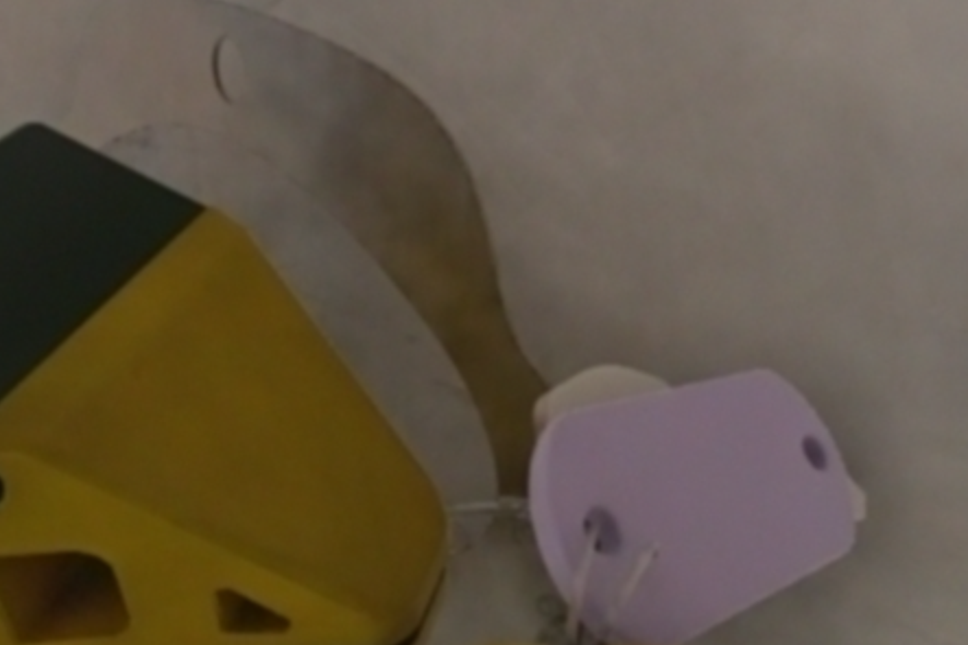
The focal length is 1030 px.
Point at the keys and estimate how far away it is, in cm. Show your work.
Position in the image: (663, 477)
Edges: (555, 387), (715, 623)
Apparent size = sqrt((715 - 555)**2 + (623 - 387)**2) = 285 px
Real size ~ 2.5 cm
Depth = focal length * real size / apparent size = 1030 * 2.5 / 285 = 9.0 cm
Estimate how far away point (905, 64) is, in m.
0.163
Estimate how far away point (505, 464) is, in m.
0.107
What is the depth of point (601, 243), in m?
0.177
